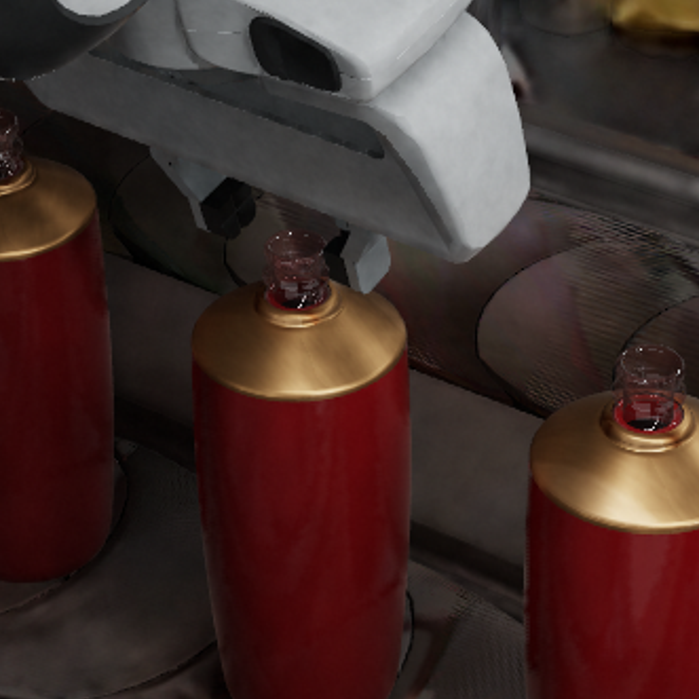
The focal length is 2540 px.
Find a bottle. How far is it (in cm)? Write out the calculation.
Pixel: (265, 417)
Edge pixels: (196, 486), (411, 478)
Span in the image = √((411 − 196)² + (486 − 478)²) = 215 px
Actual span ≈ 8.0 cm
Depth = focal length × actual span ÷ span in the image = 2540 × 8.0 ÷ 215 = 94.5 cm
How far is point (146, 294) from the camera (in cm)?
124.2
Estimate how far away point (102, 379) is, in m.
1.03
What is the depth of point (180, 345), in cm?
120.4
